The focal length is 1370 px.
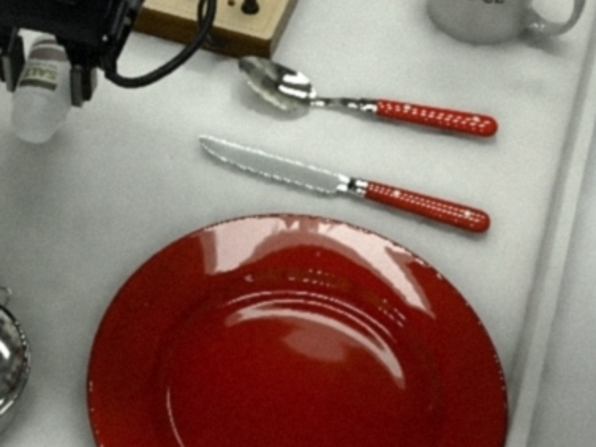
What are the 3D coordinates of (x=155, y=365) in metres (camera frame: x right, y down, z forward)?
(-0.089, 0.089, 0.850)

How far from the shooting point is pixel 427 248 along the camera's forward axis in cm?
93.9

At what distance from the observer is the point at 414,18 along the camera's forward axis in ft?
3.521

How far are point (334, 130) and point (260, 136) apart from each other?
0.055 metres

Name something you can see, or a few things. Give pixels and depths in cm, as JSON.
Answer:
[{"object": "red plate", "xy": [199, 417], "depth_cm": 83.8}]

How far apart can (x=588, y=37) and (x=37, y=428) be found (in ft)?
1.741

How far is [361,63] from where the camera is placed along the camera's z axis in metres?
1.039

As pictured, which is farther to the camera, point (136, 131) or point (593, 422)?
point (136, 131)

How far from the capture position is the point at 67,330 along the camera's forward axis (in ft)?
2.861

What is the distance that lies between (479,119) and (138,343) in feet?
1.023

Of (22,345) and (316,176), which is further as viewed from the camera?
(316,176)

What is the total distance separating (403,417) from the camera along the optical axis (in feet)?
2.799

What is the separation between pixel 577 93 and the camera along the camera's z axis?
1032 mm

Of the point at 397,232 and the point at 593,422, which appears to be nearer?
the point at 593,422

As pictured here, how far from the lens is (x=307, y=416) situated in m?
0.845

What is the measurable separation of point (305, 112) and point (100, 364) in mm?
272

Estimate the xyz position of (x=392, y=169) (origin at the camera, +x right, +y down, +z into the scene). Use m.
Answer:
(0.067, -0.038, 0.978)

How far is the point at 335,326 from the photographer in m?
0.888
